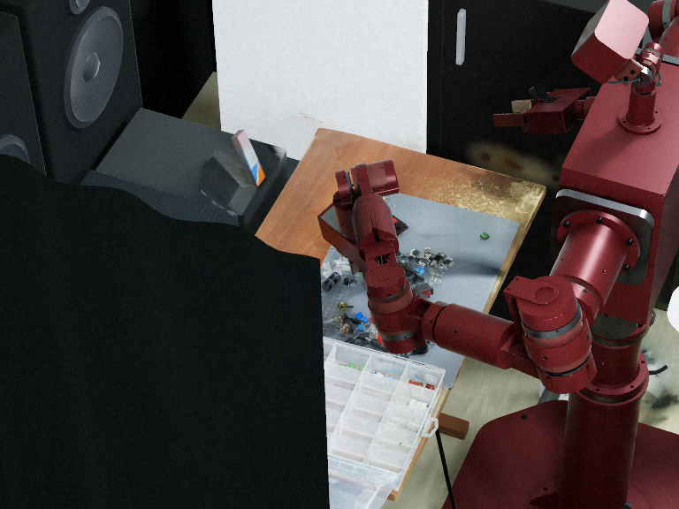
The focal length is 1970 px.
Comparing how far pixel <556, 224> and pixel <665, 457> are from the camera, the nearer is pixel <556, 224>.
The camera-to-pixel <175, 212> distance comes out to 12.4 ft.
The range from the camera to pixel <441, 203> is 12.2 ft.
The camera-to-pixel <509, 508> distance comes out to 12.7 ft.
